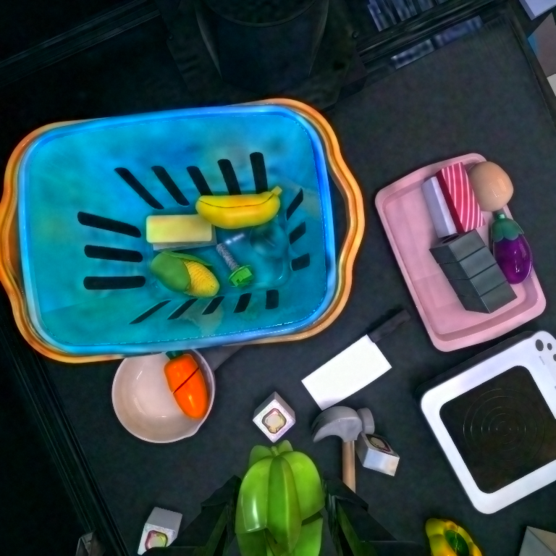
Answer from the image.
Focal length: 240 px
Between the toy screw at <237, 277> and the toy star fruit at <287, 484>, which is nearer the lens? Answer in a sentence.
Of the toy star fruit at <287, 484> and the toy screw at <237, 277>, the one in front from the camera's view is the toy star fruit.
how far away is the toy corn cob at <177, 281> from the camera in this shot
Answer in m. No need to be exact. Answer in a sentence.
The range from the camera to the toy corn cob at <177, 281> is 0.26 meters.
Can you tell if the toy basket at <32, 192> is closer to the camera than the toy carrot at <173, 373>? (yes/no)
yes
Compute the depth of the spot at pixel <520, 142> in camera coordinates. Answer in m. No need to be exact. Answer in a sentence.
The estimated depth of the spot at pixel <520, 142> from the camera is 0.32 meters.
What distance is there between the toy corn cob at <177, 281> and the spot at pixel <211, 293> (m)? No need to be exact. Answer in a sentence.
The distance of the toy corn cob at <177, 281> from the spot at pixel <211, 293> is about 0.04 meters.
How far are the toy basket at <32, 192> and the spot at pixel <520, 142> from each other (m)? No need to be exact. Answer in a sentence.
A straight line from the toy basket at <32, 192> to the spot at pixel <520, 142> would be 0.53 meters long.
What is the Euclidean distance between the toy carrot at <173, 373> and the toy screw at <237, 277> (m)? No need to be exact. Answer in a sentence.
Going straight from the toy carrot at <173, 373> to the toy screw at <237, 277> covers 0.13 meters.
